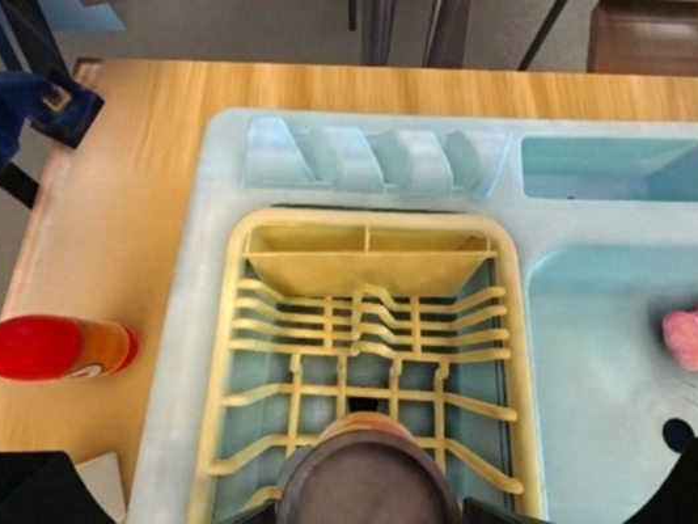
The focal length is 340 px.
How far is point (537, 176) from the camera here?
8.02 inches

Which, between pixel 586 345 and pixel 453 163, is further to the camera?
pixel 586 345

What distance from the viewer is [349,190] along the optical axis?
162mm

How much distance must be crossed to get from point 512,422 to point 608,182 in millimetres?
163

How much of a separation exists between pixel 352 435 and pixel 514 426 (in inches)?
2.50

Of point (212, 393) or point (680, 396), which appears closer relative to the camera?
point (212, 393)

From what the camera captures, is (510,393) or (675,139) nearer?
(510,393)

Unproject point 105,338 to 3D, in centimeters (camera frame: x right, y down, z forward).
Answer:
(-14.1, 4.4, 19.8)

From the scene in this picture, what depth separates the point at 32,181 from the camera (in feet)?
0.880

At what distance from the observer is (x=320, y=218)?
0.152m

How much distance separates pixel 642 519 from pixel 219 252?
15.7 cm

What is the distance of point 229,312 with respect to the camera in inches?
5.60

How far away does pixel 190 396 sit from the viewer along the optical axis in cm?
14.2

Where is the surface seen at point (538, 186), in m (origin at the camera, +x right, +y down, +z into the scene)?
(0.117, -0.046, 0.203)

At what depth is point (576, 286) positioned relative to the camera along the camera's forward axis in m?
0.195

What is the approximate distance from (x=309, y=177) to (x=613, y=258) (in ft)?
0.521

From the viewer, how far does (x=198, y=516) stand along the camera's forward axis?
0.403 feet
